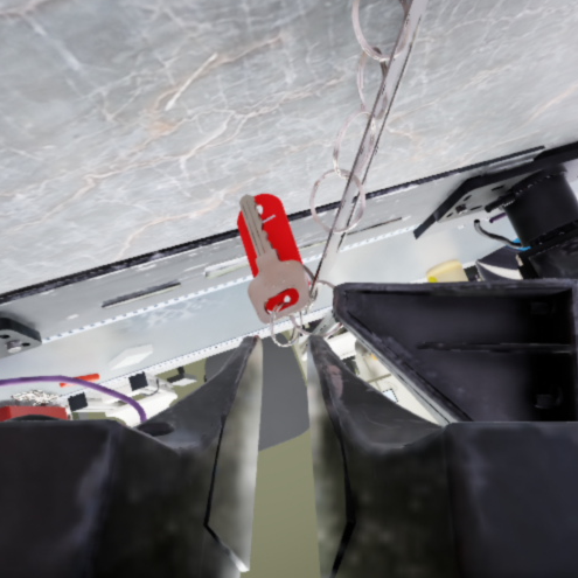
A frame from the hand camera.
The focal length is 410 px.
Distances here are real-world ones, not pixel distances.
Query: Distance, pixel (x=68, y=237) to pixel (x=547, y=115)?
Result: 37cm
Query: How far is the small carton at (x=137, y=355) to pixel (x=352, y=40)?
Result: 50cm
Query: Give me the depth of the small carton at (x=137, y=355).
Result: 57cm
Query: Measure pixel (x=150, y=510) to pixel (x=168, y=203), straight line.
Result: 24cm
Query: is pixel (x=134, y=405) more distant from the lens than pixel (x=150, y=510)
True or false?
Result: true
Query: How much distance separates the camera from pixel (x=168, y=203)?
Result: 26cm
